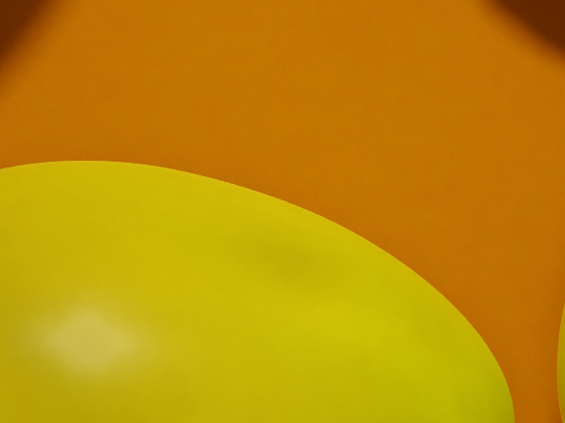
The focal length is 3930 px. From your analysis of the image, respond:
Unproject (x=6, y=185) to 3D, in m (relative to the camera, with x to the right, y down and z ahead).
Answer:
(-0.042, -0.004, 0.594)

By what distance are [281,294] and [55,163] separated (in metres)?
0.045

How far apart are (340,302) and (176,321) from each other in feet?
0.087

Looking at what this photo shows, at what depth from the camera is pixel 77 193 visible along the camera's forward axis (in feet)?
1.936

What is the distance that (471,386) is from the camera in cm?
59.6

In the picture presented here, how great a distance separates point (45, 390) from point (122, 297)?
18mm

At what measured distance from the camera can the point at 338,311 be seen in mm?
585

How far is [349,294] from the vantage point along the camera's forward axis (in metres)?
0.588

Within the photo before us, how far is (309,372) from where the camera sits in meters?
0.579

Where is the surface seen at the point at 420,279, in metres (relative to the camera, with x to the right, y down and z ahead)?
(0.021, 0.010, 0.605)

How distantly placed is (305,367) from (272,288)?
0.043 feet

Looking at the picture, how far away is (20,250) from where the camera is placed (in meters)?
0.581

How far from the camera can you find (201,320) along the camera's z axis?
1.892 ft

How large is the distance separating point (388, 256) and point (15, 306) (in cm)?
6.3

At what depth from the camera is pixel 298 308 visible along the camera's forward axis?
583 mm

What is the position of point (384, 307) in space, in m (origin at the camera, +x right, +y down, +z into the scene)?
(0.015, 0.014, 0.591)

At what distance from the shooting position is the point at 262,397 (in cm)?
57.6

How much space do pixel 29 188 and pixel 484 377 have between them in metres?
0.075
